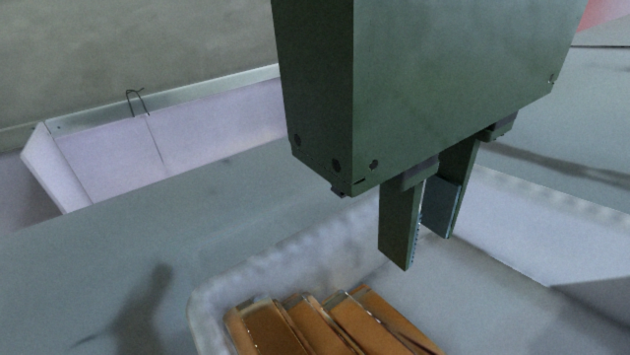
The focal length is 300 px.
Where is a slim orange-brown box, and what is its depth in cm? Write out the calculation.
Location: (368, 325)
Edges: (355, 344), (377, 319)
Span in the image = √((377 - 355)² + (344 - 319)²) = 33 px
True span ≈ 2.6 cm
Distance from the camera = focal length · true span / span in the image = 300 · 2.6 / 33 = 23.6 cm
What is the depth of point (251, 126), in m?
1.781
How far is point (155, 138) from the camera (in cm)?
150.5
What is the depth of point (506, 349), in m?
0.247
